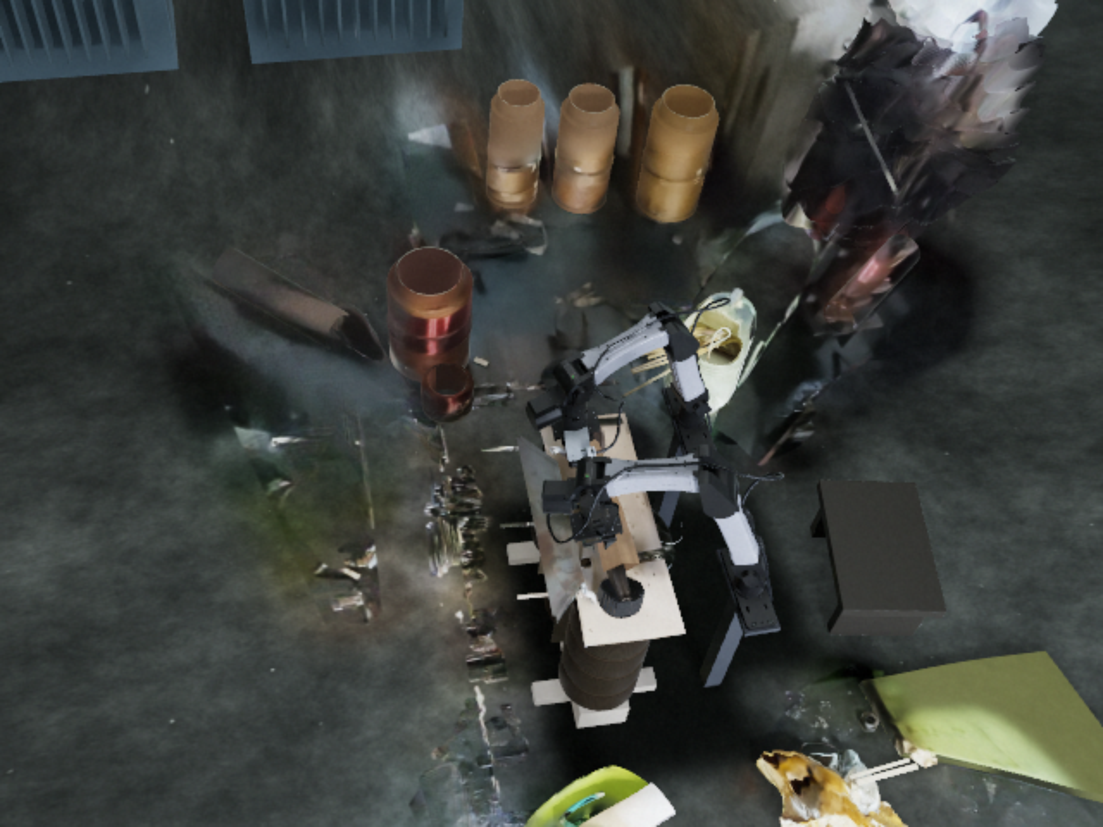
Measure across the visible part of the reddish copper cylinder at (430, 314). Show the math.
Real size ≈ 22.9 cm
Opposite edges: (388, 314), (471, 314)
Apparent size = 471 - 388 = 83 px
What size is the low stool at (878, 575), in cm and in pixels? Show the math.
Real size ≈ 40.0 cm
Opposite edges: (862, 480), (889, 635)
Apparent size = sqrt((889 - 862)^2 + (635 - 480)^2) = 157 px
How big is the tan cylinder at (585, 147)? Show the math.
Real size ≈ 41.5 cm
Opposite edges: (577, 213), (593, 84)
Apparent size = sqrt((593 - 577)^2 + (213 - 84)^2) = 130 px
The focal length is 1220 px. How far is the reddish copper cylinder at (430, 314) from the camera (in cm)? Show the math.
Depth = focal length * real size / apparent size = 1220 * 22.9 / 83 = 336.6 cm
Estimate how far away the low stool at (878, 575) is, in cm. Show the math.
Depth = focal length * real size / apparent size = 1220 * 40.0 / 157 = 310.8 cm
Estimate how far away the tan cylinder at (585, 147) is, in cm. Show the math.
Depth = focal length * real size / apparent size = 1220 * 41.5 / 130 = 389.5 cm
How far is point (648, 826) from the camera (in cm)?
264.0
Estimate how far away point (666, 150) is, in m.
3.774
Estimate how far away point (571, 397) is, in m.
2.499
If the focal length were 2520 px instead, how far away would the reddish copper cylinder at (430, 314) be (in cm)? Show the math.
Depth = focal length * real size / apparent size = 2520 * 22.9 / 83 = 695.3 cm
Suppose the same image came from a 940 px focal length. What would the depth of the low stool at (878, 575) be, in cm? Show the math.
Depth = focal length * real size / apparent size = 940 * 40.0 / 157 = 239.5 cm
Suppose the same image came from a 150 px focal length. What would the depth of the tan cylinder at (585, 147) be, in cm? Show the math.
Depth = focal length * real size / apparent size = 150 * 41.5 / 130 = 47.9 cm
